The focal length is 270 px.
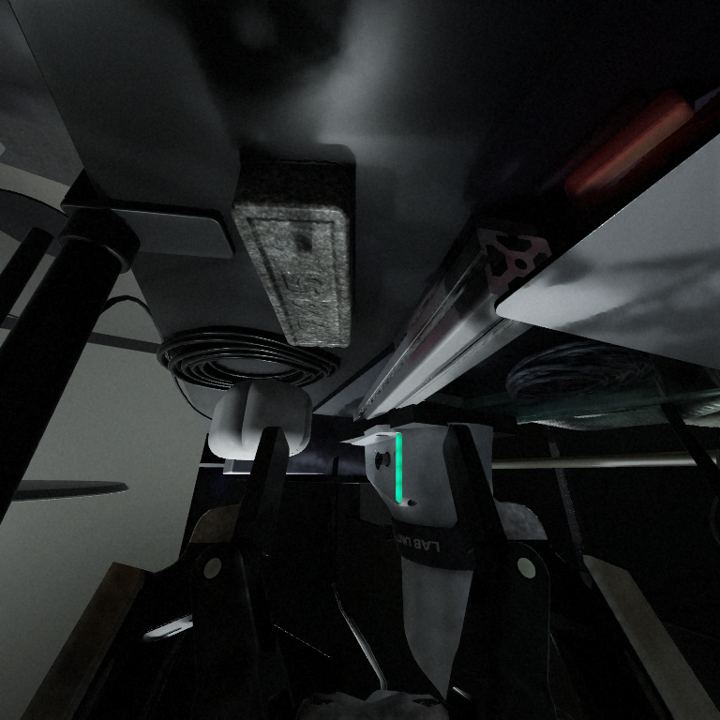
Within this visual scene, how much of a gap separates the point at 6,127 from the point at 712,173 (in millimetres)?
1565

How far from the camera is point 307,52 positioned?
3.41 inches

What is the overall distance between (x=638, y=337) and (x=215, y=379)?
38.7 cm

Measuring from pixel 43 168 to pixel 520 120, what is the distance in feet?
5.111

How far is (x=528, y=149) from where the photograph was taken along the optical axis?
11.1 centimetres

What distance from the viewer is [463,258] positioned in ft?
0.464

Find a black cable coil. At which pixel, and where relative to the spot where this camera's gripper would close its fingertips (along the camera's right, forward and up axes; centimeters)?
(306, 377), offset (-6.7, 20.7, 0.7)

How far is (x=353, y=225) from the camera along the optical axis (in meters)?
0.146

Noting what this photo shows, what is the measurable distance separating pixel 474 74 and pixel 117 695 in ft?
0.681

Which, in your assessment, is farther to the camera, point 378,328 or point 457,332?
point 378,328

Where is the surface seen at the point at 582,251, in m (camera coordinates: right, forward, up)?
(0.074, 0.089, 0.036)

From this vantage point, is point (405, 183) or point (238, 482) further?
point (238, 482)

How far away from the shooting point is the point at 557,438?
1.143 metres

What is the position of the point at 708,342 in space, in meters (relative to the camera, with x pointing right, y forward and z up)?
(0.185, 0.143, 0.009)

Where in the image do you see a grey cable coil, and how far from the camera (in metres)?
(523, 378), 0.269 metres

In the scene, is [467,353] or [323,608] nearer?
[467,353]

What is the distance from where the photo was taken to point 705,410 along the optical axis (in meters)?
0.256

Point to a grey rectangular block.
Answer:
[313, 252]

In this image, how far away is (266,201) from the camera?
106 mm

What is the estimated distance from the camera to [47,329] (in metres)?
0.110
